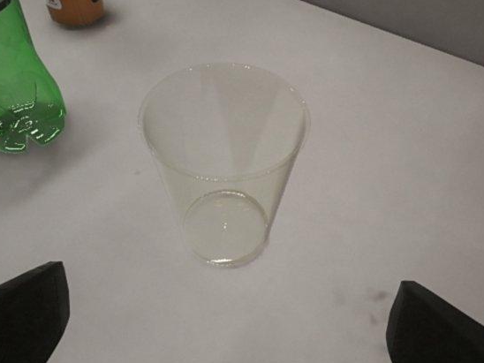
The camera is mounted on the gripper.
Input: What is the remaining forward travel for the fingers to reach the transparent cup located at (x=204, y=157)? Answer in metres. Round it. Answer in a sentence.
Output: The forward offset of the transparent cup located at (x=204, y=157) from the gripper's fingertips along the tool axis is 0.12 metres.
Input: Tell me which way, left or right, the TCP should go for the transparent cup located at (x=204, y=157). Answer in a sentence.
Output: The transparent cup located at (x=204, y=157) lies to the gripper's left.
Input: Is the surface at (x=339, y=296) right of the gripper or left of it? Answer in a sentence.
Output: Relative to the gripper, the surface at (x=339, y=296) is on the right.
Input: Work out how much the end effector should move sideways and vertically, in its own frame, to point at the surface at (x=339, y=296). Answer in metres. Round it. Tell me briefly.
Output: Go 0.06 metres right and 0.06 metres down.
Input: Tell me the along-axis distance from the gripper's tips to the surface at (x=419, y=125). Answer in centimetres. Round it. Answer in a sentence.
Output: Moving straight along its axis, the tool tip reaches the level of the surface at (x=419, y=125) after 21 centimetres.
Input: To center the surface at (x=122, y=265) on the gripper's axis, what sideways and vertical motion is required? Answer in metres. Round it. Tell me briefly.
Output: You'd move 0.07 metres left and 0.04 metres down.
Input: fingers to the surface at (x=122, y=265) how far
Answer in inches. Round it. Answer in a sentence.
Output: Right now, the surface at (x=122, y=265) is 5 inches from the gripper tips.
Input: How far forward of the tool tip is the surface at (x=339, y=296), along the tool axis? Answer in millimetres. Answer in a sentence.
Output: The remaining forward travel before the fingers are even with the surface at (x=339, y=296) is 89 millimetres.
